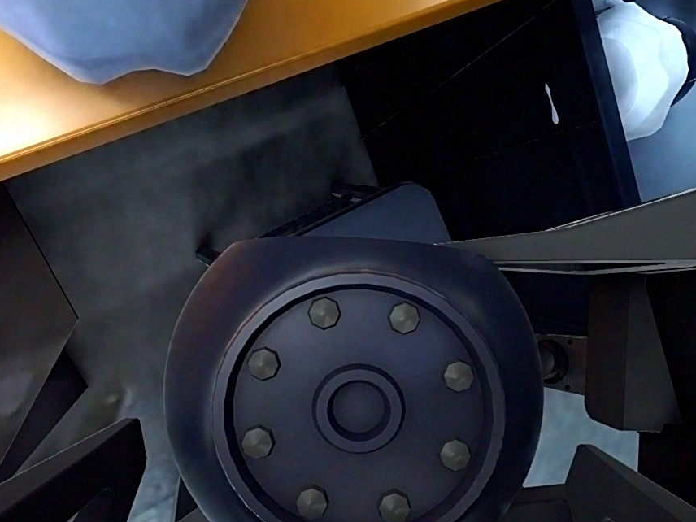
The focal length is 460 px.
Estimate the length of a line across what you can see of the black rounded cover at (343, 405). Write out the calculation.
Real size ≈ 8.4 cm
Edge pixels: (163, 396), (542, 416)
Size in pixels = √((542 − 163)² + (416 − 396)²) = 380 px
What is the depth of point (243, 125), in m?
0.941
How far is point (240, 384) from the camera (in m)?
0.092
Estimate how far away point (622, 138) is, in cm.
41.7
